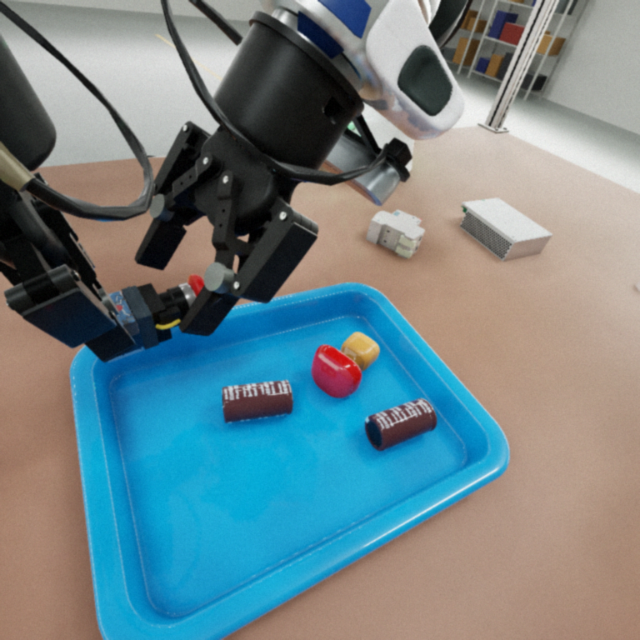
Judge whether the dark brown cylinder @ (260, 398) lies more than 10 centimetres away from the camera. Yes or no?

Yes.

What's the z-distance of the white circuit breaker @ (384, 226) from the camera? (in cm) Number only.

61.0

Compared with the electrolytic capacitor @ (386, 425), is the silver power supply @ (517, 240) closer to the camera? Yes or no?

No.

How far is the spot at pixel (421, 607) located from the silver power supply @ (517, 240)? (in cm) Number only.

54.1

